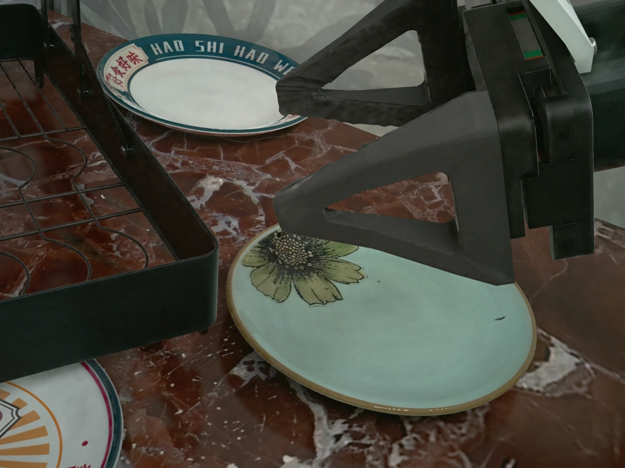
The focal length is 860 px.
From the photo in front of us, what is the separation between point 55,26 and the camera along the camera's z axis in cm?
88.1

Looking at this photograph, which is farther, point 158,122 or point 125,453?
point 158,122

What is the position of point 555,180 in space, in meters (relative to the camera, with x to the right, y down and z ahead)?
(0.074, -0.017, 0.265)

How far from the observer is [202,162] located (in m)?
0.706

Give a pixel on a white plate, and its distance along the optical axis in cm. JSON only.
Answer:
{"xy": [229, 71], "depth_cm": 84.2}

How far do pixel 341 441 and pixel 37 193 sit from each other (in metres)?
0.302

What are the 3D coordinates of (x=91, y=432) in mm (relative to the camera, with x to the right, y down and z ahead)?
(-113, 101, 440)

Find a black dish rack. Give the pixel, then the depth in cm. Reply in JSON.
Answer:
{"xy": [85, 308], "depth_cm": 43.1}

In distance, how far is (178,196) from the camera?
506mm

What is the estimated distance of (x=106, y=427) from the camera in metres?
0.439

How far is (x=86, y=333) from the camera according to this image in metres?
0.440

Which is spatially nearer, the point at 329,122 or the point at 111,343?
the point at 111,343

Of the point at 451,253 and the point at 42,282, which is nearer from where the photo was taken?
the point at 451,253

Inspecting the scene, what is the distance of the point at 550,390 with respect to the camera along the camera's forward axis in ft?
1.778

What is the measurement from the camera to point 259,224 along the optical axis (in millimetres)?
644

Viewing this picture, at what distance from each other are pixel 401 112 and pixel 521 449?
0.243 m

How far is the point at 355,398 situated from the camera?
1.561 feet

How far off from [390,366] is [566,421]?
0.365 feet

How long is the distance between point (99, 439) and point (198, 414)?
0.205ft
